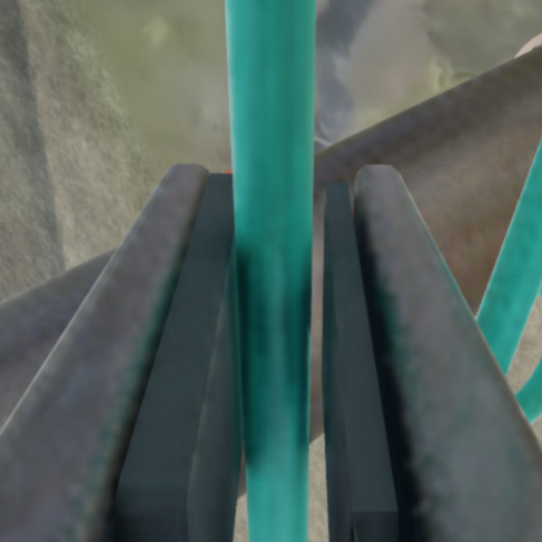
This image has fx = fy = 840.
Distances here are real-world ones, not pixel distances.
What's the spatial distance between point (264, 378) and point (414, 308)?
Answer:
1.8 centimetres
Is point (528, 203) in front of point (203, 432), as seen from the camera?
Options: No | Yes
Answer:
No
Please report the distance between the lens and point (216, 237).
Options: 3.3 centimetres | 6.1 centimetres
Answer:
6.1 centimetres
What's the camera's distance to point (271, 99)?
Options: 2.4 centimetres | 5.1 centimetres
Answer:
5.1 centimetres
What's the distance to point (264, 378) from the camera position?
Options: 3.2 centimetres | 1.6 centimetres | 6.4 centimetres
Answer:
6.4 centimetres
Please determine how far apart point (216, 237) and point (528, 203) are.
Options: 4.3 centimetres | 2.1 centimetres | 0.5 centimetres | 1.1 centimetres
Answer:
4.3 centimetres
